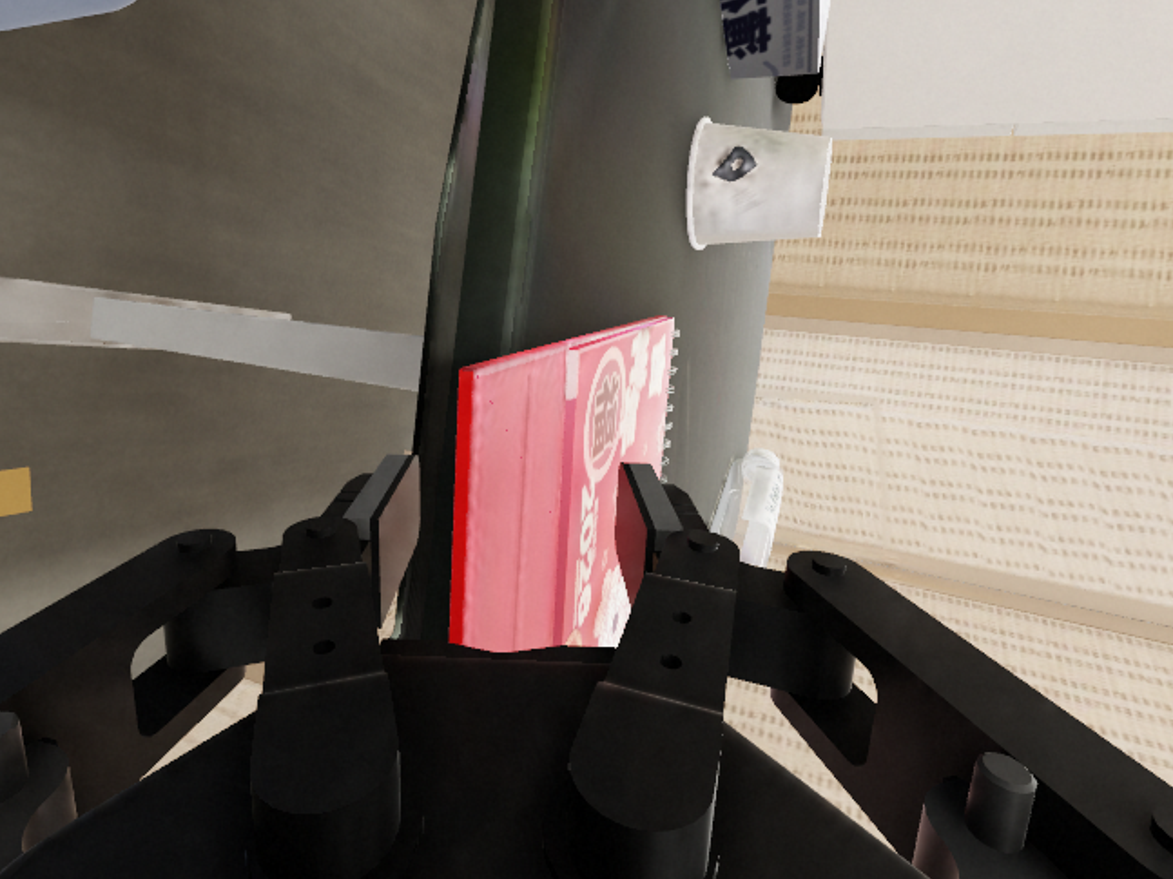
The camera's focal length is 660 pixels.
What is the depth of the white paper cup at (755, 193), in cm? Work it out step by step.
Real size ~ 6.2 cm
Opposite edges: (750, 240), (764, 128)
Apparent size = sqrt((764 - 750)**2 + (240 - 128)**2) = 113 px
Depth = focal length * real size / apparent size = 660 * 6.2 / 113 = 36.2 cm
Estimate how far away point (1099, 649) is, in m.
0.896
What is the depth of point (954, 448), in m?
1.065
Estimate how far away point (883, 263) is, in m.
1.163
